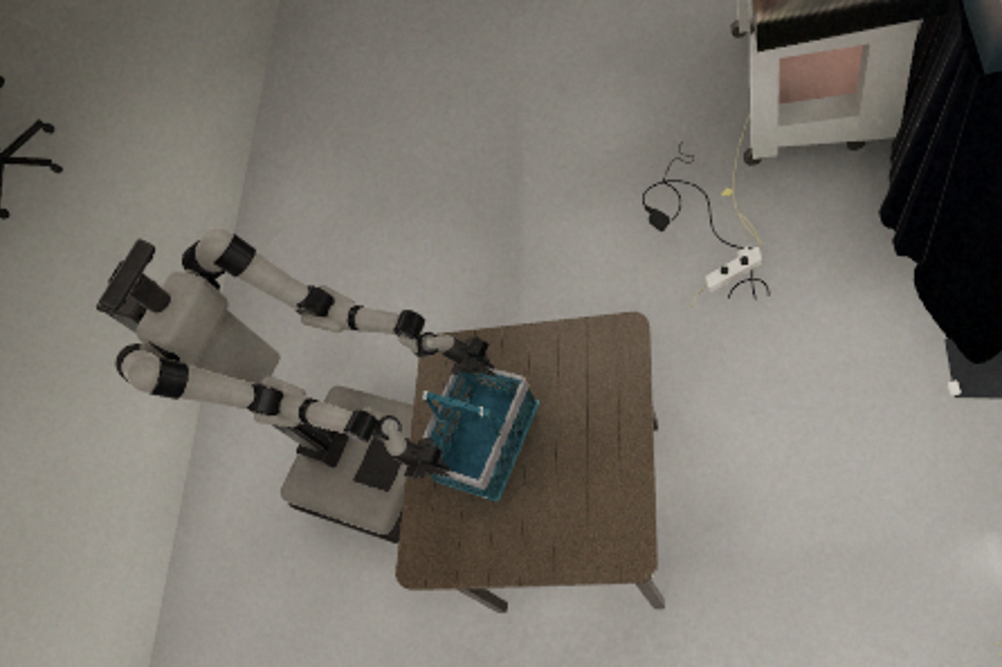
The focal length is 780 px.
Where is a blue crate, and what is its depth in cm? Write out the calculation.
Position in the image: (488, 443)
Opposite edges: (434, 414), (522, 443)
Size in pixels = sqrt((522 - 434)^2 + (443 - 414)^2) = 93 px
True size ≈ 25.1 cm
Depth = focal length * true size / size in pixels = 780 * 25.1 / 93 = 210.5 cm
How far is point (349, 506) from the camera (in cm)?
268.8
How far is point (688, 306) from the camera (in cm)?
291.3
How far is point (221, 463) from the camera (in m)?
3.151
